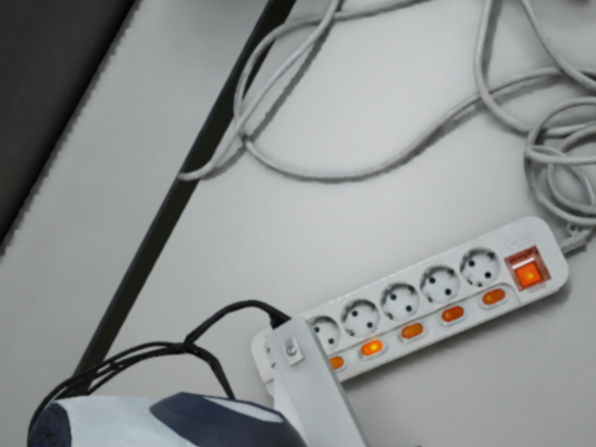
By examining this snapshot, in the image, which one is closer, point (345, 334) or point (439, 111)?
point (345, 334)

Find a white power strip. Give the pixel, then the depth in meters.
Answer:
(369, 333), 0.832 meters

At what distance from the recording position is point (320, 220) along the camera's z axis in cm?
88.3

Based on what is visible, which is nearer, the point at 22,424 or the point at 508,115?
the point at 508,115

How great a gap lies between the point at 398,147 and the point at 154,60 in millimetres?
296

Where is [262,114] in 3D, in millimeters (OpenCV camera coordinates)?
(-39, -119, 914)

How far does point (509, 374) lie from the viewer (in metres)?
0.822

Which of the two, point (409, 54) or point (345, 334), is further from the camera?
point (409, 54)

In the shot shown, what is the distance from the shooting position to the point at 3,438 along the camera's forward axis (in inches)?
35.64

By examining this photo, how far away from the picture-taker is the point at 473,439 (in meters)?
0.818

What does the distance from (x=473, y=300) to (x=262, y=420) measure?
378mm

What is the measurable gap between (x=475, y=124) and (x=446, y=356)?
0.790ft

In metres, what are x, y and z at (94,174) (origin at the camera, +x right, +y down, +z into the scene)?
(-0.230, -0.055, 0.937)

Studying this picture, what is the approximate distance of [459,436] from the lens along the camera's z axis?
0.821 metres

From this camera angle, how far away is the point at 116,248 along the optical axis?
3.014 feet

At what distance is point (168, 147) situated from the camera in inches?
36.53

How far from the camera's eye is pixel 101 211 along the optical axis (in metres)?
0.928

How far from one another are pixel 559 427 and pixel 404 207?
26.3 cm
